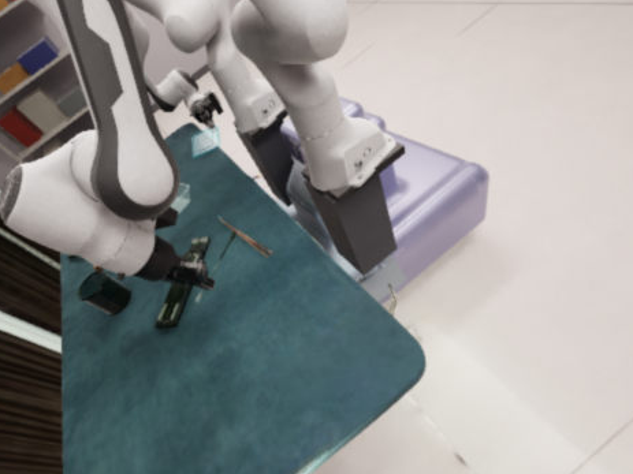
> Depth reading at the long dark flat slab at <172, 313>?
It's about 727 millimetres away.
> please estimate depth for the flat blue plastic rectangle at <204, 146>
Maybe 1211 millimetres.
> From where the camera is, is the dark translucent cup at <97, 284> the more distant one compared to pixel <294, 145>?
Nope.
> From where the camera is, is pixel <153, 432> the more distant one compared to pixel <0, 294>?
Nope.
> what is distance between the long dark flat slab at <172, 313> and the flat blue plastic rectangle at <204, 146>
That's roughly 711 millimetres.
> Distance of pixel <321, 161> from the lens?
Roughly 758 millimetres.
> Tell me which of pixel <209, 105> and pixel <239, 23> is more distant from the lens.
Probably pixel <209, 105>.
